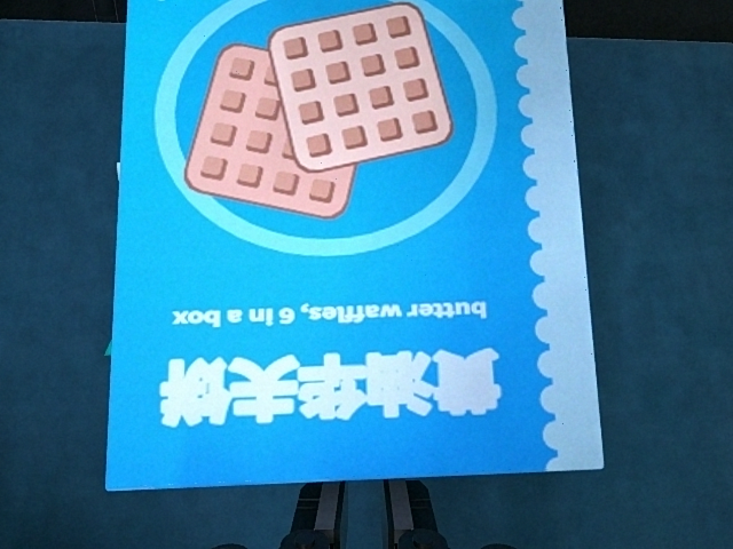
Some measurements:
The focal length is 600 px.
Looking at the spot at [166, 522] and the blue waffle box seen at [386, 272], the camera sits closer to the blue waffle box seen at [386, 272].
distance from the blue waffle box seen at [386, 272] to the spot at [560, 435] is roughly 6.6 cm
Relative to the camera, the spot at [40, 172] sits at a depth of 29.9 cm.
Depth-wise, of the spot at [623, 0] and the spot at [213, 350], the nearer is the spot at [213, 350].
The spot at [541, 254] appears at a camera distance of 17.5 cm.
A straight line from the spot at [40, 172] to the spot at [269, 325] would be 19.7 cm long.
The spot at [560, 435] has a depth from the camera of 16.5 cm.
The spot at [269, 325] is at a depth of 17.1 cm.
